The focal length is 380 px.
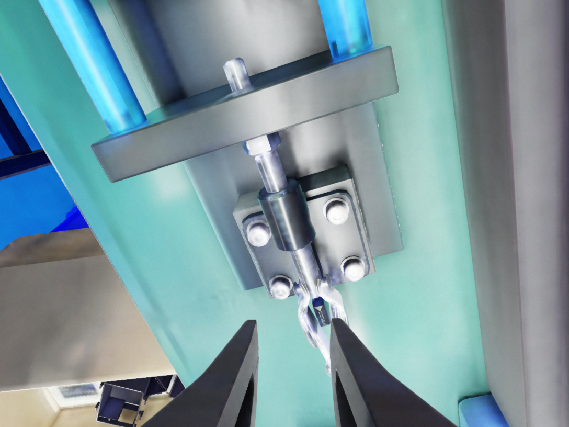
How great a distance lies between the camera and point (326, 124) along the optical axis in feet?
0.637

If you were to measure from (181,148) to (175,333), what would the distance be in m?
0.194

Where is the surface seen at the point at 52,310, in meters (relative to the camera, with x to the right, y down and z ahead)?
(-0.323, 0.135, 0.530)

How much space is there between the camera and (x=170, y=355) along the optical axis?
0.289 metres

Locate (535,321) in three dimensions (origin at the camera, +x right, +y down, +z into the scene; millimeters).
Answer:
(129, 55, 187)

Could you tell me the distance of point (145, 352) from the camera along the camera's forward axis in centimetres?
45.7

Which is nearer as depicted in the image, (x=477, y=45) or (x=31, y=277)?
(x=477, y=45)

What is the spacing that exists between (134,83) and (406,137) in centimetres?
15.1

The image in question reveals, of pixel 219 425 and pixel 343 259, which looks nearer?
pixel 219 425

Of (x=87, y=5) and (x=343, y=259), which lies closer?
(x=87, y=5)

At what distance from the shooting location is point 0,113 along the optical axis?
0.805 m

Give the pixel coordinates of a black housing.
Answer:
(113, 396)

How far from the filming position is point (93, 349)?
1.551ft

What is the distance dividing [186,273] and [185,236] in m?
0.029

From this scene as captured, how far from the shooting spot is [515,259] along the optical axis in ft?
0.572

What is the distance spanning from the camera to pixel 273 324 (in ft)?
0.895

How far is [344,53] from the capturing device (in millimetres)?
119

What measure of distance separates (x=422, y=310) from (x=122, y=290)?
42.8 centimetres
